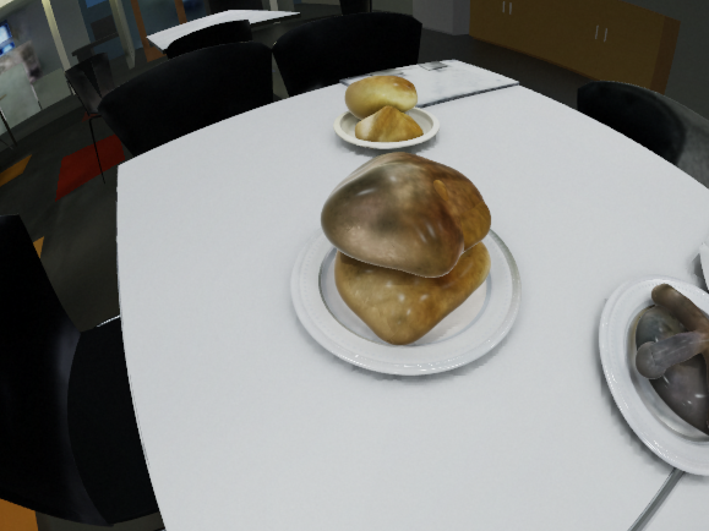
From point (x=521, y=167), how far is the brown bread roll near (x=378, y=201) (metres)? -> 0.28
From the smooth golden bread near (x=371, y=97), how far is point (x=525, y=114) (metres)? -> 0.27
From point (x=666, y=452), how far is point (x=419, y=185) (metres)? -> 0.25
